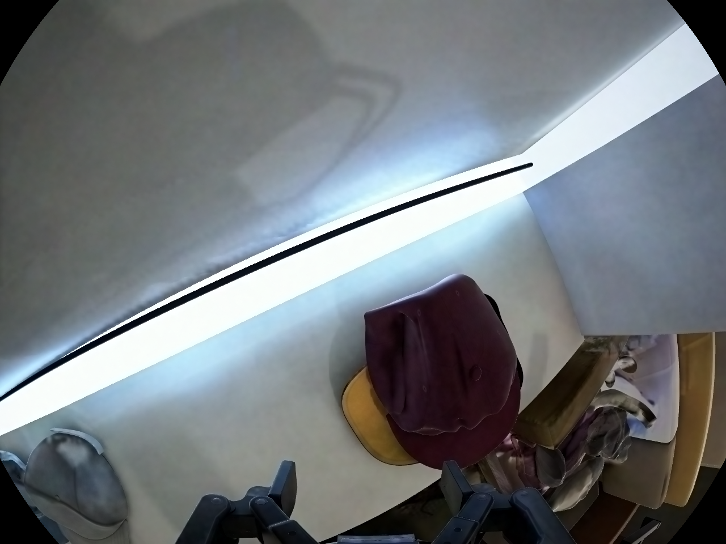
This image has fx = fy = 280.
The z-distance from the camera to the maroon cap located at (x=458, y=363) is 195 mm.
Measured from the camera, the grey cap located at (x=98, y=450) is 209 mm away.
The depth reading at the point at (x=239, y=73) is 66 mm.
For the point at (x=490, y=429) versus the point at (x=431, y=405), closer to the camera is the point at (x=431, y=405).
